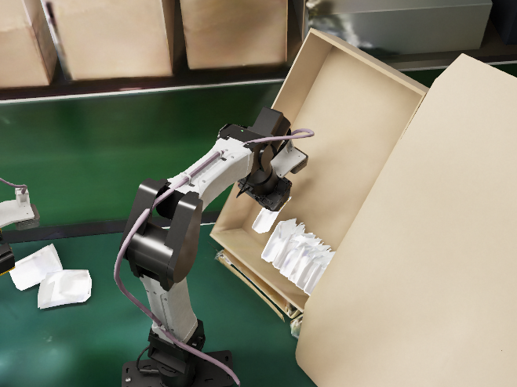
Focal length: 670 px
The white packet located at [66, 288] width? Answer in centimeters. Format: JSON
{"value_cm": 10}
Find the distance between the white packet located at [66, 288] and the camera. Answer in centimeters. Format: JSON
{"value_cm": 133}
